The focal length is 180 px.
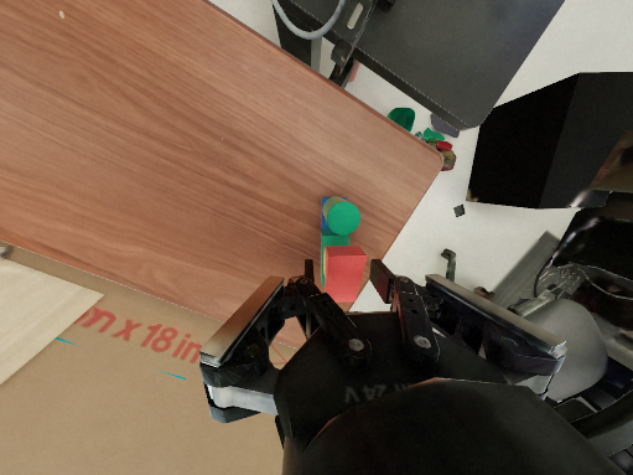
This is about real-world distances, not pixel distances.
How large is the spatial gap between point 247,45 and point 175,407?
428 mm

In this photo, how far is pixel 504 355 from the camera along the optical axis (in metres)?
0.073

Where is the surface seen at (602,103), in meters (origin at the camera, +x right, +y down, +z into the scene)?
(0.920, -0.431, 0.583)

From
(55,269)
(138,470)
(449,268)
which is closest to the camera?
(138,470)

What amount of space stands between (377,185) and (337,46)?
0.451 feet

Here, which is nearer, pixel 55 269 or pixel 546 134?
pixel 55 269

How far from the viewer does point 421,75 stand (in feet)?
0.662

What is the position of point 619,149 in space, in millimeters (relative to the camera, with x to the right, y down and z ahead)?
(1026, -299, 614)

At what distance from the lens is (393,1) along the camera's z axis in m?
0.174

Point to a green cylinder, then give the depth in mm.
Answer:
(344, 213), 158 mm

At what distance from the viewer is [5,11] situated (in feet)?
0.556

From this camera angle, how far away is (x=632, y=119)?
1.969 feet

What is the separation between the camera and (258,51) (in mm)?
185

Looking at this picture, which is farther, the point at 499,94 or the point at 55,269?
the point at 55,269

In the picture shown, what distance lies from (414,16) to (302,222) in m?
0.243

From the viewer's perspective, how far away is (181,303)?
10.33 inches

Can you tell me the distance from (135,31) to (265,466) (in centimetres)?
51.1

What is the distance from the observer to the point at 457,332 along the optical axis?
0.102 m
